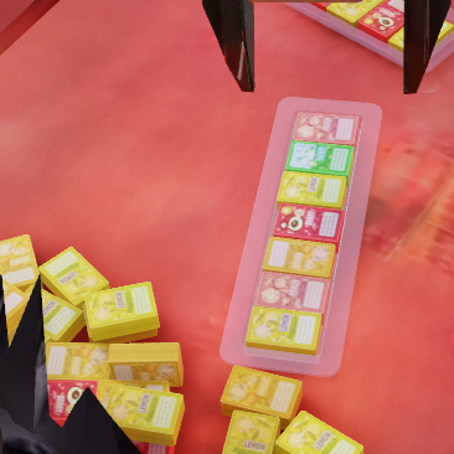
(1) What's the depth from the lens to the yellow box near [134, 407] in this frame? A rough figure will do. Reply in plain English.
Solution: I'd estimate 44 cm.
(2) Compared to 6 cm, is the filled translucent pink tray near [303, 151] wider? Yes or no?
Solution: no
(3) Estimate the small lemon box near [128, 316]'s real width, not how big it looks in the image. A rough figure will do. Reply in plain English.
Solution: That'd be about 2 cm.
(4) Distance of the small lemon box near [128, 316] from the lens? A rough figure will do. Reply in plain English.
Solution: 47 cm from the camera.
